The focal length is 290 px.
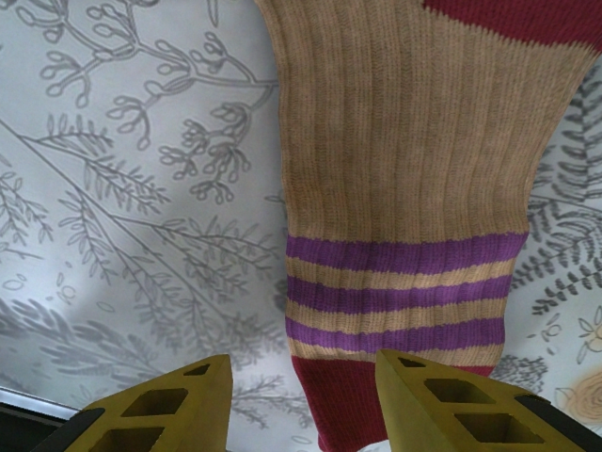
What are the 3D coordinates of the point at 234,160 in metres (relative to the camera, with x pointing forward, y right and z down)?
(0.107, -0.025, -0.024)

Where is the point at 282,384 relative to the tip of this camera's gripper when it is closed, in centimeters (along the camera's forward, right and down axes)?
(5.3, -1.0, 3.5)

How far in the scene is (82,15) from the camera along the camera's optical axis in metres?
0.089

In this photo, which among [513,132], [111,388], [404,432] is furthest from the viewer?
[111,388]

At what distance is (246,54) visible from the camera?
9.5cm

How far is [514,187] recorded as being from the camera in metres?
0.108

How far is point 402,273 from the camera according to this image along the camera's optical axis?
4.26 inches

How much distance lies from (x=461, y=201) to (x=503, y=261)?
28 mm

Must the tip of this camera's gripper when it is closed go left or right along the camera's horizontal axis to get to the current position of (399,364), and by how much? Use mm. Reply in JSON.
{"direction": "right", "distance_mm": 25}

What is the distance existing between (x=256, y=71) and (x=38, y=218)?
0.103 m

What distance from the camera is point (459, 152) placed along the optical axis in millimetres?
99

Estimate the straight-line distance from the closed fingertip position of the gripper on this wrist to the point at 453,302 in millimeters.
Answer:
67

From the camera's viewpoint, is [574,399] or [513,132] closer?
[513,132]

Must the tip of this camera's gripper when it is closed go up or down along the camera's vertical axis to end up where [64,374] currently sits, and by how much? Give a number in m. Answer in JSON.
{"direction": "down", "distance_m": 0.029}

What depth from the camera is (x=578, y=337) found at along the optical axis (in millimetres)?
143

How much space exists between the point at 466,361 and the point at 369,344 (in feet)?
0.136

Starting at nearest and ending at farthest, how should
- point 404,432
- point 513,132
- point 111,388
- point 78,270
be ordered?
1. point 404,432
2. point 513,132
3. point 78,270
4. point 111,388

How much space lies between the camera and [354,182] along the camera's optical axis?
0.101 m

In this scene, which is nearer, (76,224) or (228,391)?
(228,391)

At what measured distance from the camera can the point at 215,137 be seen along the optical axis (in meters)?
0.104

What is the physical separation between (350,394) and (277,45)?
0.444 feet

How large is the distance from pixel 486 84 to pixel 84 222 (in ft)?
0.495

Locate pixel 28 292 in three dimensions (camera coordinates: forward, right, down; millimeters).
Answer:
(121, -120, 29)

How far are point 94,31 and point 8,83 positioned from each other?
0.118 ft

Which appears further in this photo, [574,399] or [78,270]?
[574,399]

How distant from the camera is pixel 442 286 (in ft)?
0.380

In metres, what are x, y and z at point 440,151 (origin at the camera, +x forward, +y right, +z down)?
(0.098, 0.045, -0.025)
